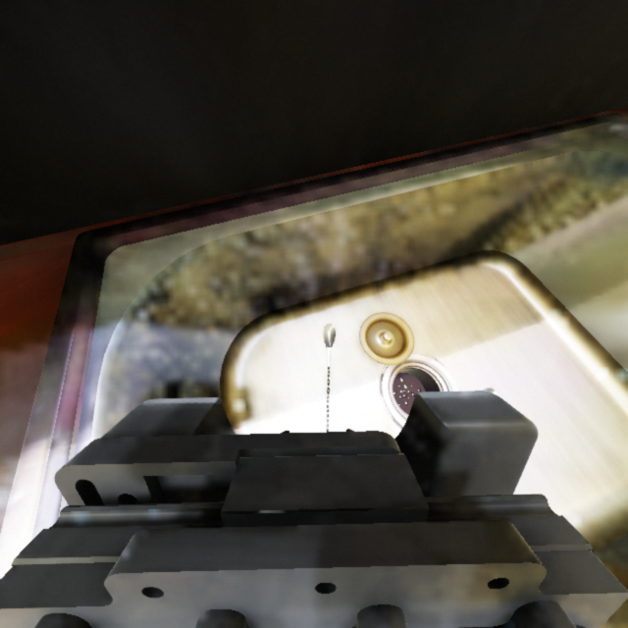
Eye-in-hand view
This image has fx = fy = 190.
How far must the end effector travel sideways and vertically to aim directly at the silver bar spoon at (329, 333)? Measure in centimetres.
right: 2.3; up: 0.5
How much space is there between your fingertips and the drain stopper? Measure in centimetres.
19.1
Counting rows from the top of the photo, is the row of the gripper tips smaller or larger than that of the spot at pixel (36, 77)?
larger
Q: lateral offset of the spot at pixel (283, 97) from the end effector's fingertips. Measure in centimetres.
left: 2.5
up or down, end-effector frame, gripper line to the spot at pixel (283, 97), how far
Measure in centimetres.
up: 23.8
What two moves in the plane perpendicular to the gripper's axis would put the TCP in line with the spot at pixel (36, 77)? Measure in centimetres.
left: 15.8; up: 22.1
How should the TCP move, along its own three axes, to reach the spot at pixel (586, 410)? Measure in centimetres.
right: 35.9; down: 7.3; forward: 9.5
